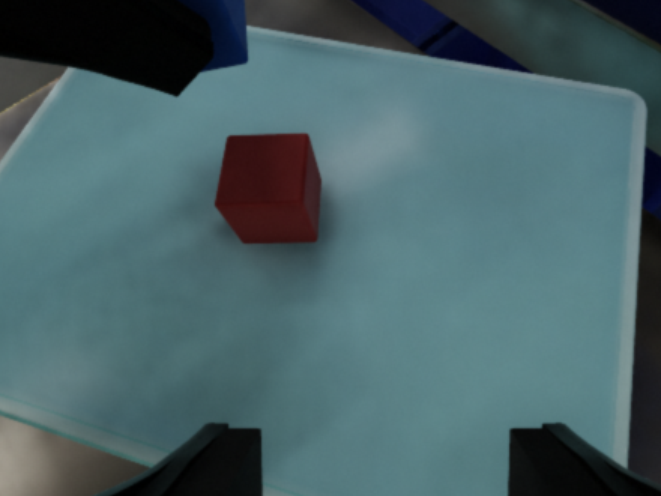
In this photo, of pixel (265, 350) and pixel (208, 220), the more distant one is pixel (208, 220).
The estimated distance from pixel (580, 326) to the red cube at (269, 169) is 13.7 cm.
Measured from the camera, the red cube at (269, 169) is 17.2 cm away.
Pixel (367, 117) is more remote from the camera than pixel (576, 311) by 5.3 cm.
